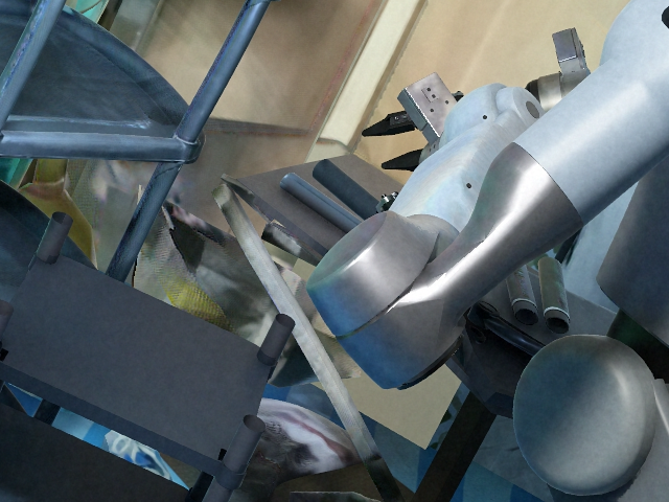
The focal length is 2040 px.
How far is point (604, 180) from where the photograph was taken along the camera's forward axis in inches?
62.25

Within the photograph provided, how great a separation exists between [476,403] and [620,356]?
3.256 ft

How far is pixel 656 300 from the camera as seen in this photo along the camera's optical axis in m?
1.803

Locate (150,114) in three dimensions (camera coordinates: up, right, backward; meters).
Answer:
(0.157, -0.213, -2.356)

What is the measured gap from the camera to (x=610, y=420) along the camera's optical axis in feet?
5.813

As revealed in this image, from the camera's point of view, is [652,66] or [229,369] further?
[229,369]

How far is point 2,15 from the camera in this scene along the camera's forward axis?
2399mm

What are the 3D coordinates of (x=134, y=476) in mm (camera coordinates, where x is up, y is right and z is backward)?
(-240, -214, -2179)

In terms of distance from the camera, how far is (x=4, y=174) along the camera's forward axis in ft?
8.627

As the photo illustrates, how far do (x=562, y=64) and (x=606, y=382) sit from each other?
531 millimetres

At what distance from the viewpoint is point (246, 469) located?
1.881 meters

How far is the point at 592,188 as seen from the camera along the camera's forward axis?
5.183 ft

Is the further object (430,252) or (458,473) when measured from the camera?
(458,473)

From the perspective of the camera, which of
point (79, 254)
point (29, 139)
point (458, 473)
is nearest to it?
point (29, 139)

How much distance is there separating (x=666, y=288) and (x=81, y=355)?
0.558 metres

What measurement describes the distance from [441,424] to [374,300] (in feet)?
5.049

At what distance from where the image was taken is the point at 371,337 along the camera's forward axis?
156.9 centimetres
